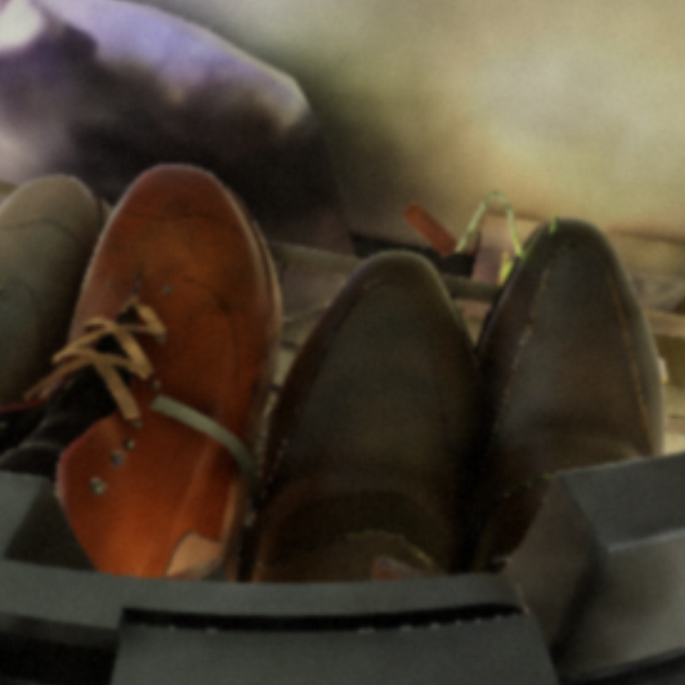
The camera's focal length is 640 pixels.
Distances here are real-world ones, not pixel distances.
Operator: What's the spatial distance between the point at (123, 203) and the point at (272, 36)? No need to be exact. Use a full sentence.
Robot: The 3D distance between the point at (123, 203) and the point at (272, 36) comes to 0.30 m.
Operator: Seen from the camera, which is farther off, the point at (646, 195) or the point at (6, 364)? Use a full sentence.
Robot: Of the point at (646, 195) and the point at (6, 364), the more distant from the viewpoint is the point at (646, 195).
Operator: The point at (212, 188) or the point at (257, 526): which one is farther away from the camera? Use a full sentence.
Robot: Comparing the point at (212, 188) with the point at (257, 526), the object at greater depth is the point at (212, 188).
